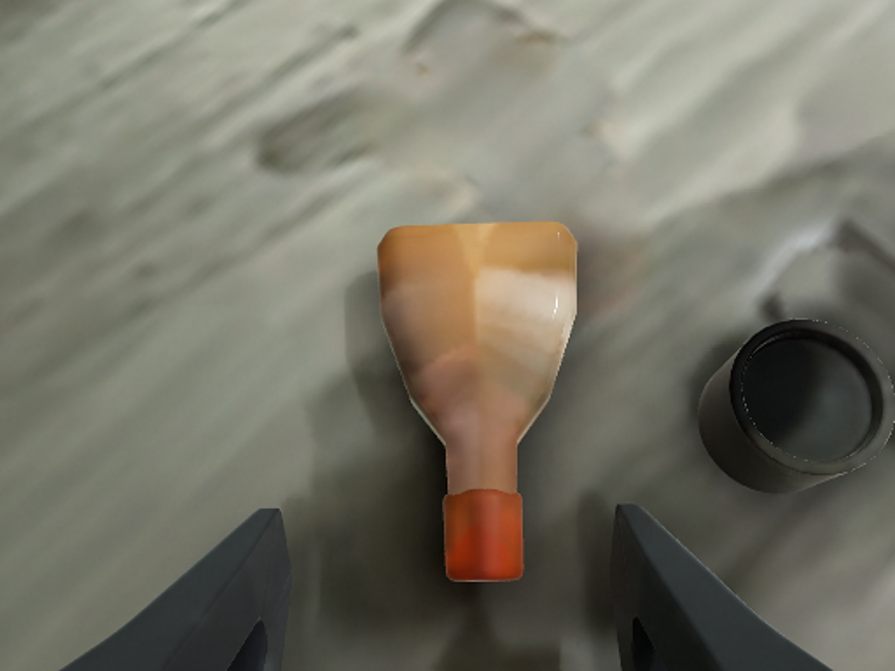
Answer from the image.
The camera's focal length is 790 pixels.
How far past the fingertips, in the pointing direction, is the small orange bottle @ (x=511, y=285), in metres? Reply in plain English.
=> Along where the gripper points, the separation between its tips and the small orange bottle @ (x=511, y=285) is 0.034 m.
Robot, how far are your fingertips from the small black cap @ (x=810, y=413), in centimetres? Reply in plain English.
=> The straight-line distance between the gripper tips and the small black cap @ (x=810, y=413) is 5.8 cm.
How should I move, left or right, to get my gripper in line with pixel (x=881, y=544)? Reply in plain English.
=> In the photo, pixel (x=881, y=544) is found to the right of the gripper.
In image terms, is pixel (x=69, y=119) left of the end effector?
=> Yes
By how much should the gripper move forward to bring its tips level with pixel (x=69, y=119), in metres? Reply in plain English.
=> Pixel (x=69, y=119) lies ahead of the gripper tips, along the gripper axis, by 0.079 m.
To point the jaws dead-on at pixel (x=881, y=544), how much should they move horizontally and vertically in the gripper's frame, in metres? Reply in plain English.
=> To line the gripper up with pixel (x=881, y=544) in its own frame, it should move 0.070 m to the right and 0.013 m down.
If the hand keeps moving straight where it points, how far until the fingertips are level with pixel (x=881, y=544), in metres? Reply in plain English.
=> Moving straight along its axis, the tool tip reaches the level of pixel (x=881, y=544) after 0.013 m.
